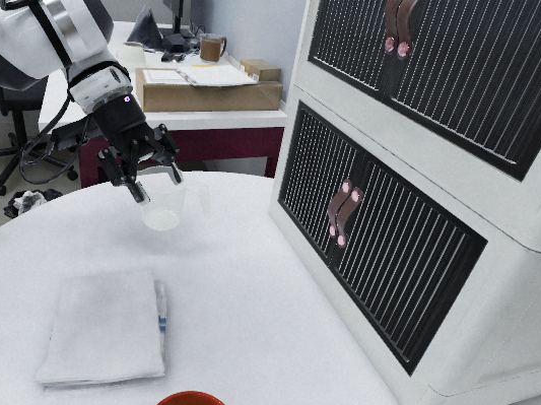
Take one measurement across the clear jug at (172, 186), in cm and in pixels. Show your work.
True size ≈ 9.7 cm
Endpoints: (169, 166), (178, 223)
Apparent size = √((178 − 169)² + (223 − 166)²) = 58 px
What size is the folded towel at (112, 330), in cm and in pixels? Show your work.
True size ≈ 14.8 cm
Endpoints: (49, 340), (166, 323)
Apparent size = √((166 − 49)² + (340 − 323)²) = 118 px
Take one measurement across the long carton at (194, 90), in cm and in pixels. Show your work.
True size ≈ 45.9 cm
Endpoints: (136, 90), (282, 90)
Apparent size = 282 − 136 = 146 px
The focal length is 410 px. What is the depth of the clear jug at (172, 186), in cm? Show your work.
Distance from the camera = focal length × true size / apparent size = 410 × 9.7 / 58 = 68.6 cm
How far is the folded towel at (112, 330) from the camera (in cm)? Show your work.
Distance from the camera = focal length × true size / apparent size = 410 × 14.8 / 118 = 51.4 cm
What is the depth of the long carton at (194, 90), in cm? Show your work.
Distance from the camera = focal length × true size / apparent size = 410 × 45.9 / 146 = 128.9 cm
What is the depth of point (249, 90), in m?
1.274
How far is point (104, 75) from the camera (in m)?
0.563
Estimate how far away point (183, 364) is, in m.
0.519
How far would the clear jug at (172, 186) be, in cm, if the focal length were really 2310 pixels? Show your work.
Distance from the camera = focal length × true size / apparent size = 2310 × 9.7 / 58 = 386.3 cm
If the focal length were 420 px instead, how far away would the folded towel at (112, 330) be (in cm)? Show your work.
Distance from the camera = focal length × true size / apparent size = 420 × 14.8 / 118 = 52.7 cm
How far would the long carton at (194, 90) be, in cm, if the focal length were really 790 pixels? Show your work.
Distance from the camera = focal length × true size / apparent size = 790 × 45.9 / 146 = 248.4 cm
